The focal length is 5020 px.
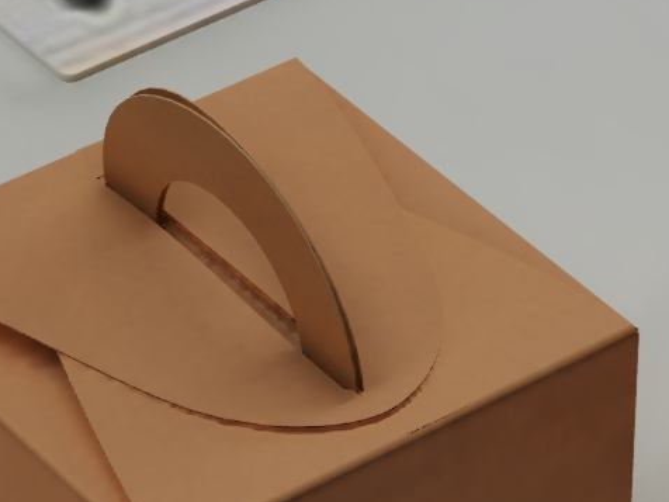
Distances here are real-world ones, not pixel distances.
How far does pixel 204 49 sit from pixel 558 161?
79mm

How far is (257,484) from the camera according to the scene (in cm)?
77.9

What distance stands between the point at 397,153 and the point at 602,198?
133mm

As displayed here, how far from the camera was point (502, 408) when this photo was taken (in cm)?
80.0

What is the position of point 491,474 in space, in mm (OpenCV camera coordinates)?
(25, 36, 807)

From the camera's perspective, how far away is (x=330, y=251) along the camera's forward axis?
2.698ft

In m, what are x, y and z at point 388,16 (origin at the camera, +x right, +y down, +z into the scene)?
(0.011, -0.048, 1.024)

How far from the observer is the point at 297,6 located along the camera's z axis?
1026 mm

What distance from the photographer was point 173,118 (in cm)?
80.4

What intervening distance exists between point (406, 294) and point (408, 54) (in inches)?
8.06

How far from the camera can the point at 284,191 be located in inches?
32.88

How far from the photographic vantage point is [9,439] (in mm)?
794

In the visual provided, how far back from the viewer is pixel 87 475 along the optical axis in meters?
0.78

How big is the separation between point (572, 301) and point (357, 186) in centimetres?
4.5

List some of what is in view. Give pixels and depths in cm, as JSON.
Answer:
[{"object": "brown paper box", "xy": [146, 357], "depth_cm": 80.0}]
